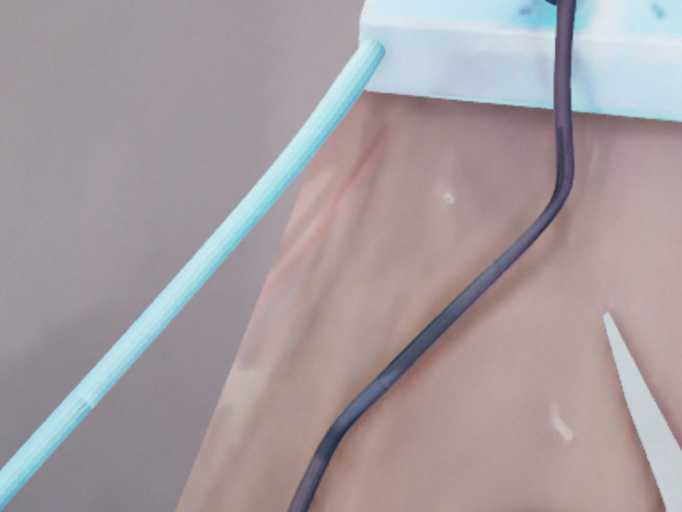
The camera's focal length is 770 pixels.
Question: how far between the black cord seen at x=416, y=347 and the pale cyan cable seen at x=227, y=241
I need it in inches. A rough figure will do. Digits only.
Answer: 3

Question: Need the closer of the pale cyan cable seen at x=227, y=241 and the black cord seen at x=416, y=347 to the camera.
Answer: pale cyan cable

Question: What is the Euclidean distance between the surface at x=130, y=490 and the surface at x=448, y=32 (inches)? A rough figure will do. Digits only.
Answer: 37

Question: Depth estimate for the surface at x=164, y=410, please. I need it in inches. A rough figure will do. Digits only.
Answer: 43

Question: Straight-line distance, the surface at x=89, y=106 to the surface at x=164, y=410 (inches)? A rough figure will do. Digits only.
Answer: 25

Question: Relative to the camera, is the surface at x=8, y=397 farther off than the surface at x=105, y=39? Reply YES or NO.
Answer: NO

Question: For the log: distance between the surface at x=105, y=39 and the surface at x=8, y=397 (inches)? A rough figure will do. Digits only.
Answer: 28

